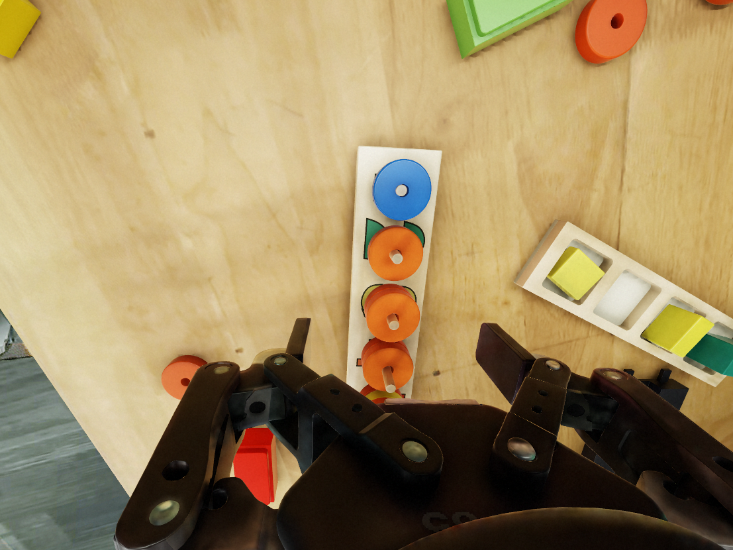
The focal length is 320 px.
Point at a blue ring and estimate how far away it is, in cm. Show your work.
Position in the image: (382, 187)
Opposite edges: (401, 159), (401, 220)
Size in the image = 220 - 159 = 61 px
Actual size: about 3.6 cm
Depth = focal length * actual size / size in the image = 320 * 3.6 / 61 = 18.9 cm
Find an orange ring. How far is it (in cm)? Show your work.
Position in the image: (377, 253)
Opposite edges: (367, 253), (422, 253)
Size in the image = 422 - 367 = 55 px
Actual size: about 3.7 cm
Depth = focal length * actual size / size in the image = 320 * 3.7 / 55 = 21.5 cm
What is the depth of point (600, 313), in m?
0.254
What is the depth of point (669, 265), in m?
0.249
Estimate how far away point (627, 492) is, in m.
0.072
